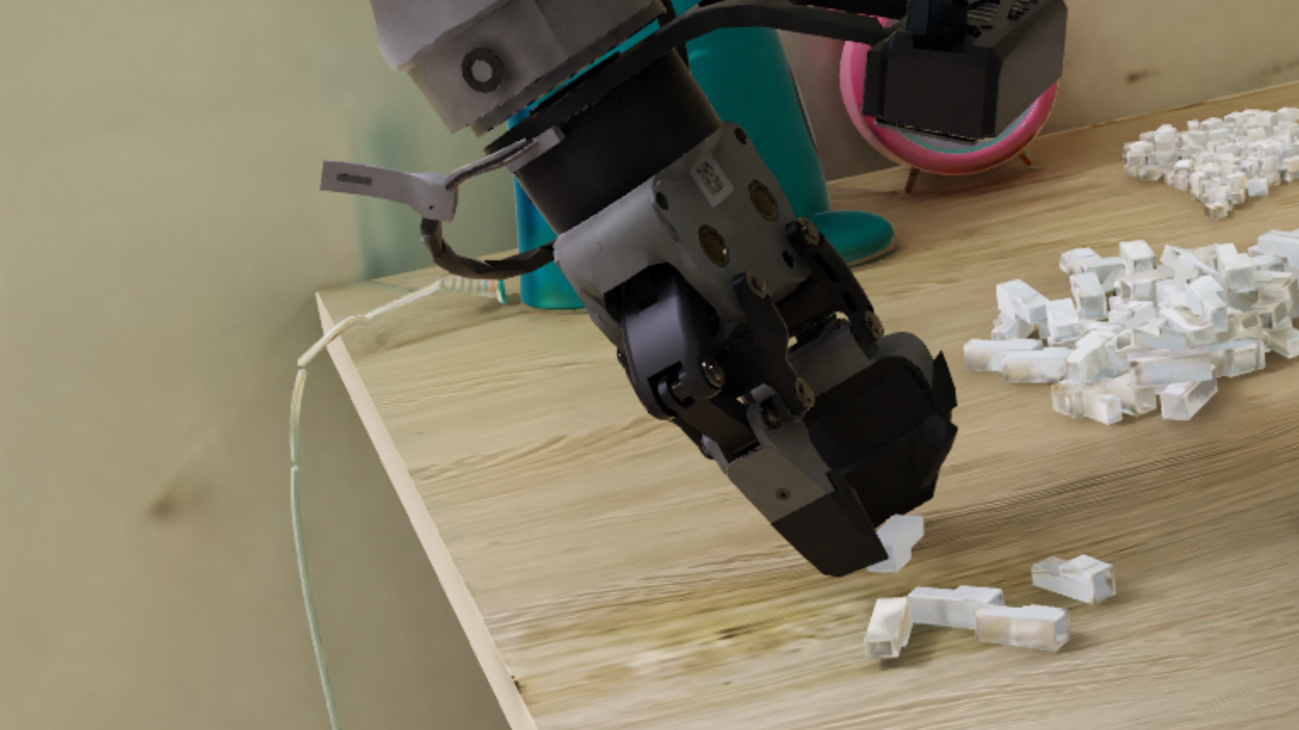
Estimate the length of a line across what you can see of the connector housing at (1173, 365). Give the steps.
True size ≈ 2.6 cm
Opposite edges: (1129, 370), (1210, 361)
Size in pixels = √((1210 − 1129)² + (370 − 361)²) = 81 px
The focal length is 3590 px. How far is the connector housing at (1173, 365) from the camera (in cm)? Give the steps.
Depth = focal length × true size / size in pixels = 3590 × 2.6 / 81 = 115.2 cm
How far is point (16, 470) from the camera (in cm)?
138.5
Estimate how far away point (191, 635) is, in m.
1.426
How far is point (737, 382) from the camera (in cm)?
99.2
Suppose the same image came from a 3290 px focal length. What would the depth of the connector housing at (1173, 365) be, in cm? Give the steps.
Depth = focal length × true size / size in pixels = 3290 × 2.6 / 81 = 105.6 cm
